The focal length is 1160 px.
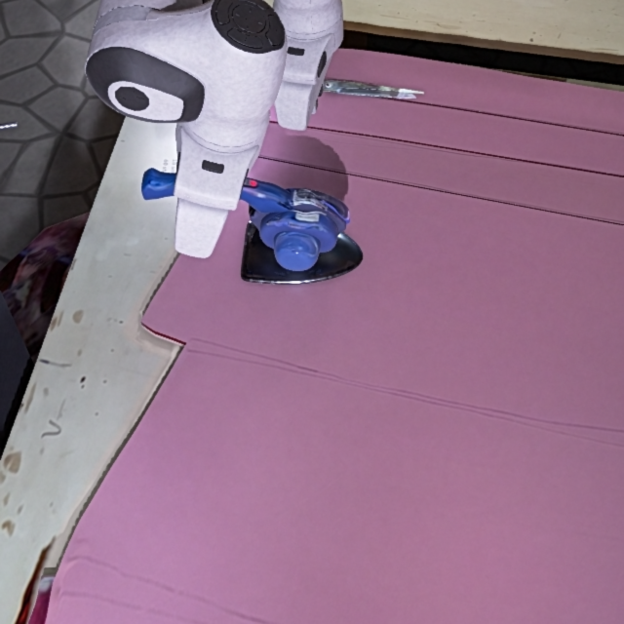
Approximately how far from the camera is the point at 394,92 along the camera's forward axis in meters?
1.685

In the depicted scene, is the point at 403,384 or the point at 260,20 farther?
the point at 403,384

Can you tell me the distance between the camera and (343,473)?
138.9 centimetres

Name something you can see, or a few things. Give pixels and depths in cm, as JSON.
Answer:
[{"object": "red handled scissors", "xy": [383, 92], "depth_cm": 168.5}, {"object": "cut pink fabric", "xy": [450, 165], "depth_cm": 161.8}]

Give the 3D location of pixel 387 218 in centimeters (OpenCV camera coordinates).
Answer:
(10.2, -12.6, 157.3)

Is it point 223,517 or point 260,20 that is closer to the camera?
point 260,20

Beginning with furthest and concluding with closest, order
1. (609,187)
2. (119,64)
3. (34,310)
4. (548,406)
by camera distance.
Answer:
(34,310) > (609,187) > (548,406) > (119,64)

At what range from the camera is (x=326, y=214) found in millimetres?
1456

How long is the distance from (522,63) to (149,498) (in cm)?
192.9

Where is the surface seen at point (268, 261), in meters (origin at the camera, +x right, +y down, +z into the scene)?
(-0.057, -0.066, 1.532)

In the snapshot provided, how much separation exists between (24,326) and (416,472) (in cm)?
135.0

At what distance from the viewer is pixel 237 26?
1021mm

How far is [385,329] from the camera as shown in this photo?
1488mm

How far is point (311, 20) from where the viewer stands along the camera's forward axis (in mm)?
1420

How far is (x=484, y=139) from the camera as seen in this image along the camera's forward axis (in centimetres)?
163.8

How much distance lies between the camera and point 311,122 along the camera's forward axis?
65.49 inches

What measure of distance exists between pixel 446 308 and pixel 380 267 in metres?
0.104

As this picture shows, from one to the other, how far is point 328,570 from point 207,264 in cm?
44.7
